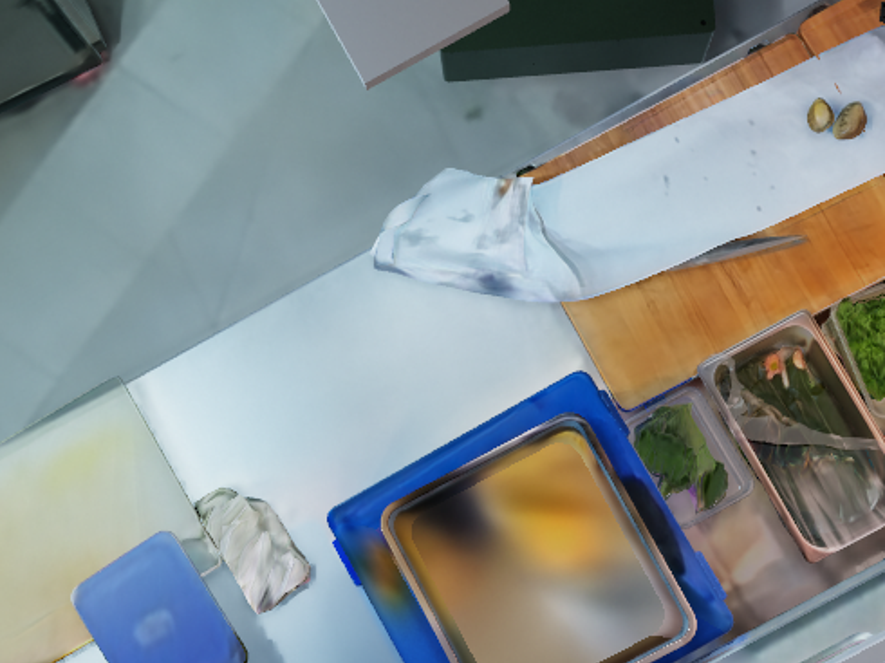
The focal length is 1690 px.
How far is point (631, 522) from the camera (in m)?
2.184
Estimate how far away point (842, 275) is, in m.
2.425
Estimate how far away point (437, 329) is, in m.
2.526
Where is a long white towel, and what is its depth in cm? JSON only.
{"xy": [549, 224], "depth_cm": 247.8}
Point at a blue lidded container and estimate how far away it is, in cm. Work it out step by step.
Pixel: (136, 616)
Edge pixels: (106, 660), (212, 594)
Span in pixels = sqrt((212 - 106)^2 + (660 - 594)^2) = 125 px
True span: about 17.8 cm
Depth = focal length * true span / span in pixels = 1690 * 17.8 / 125 = 240.7 cm
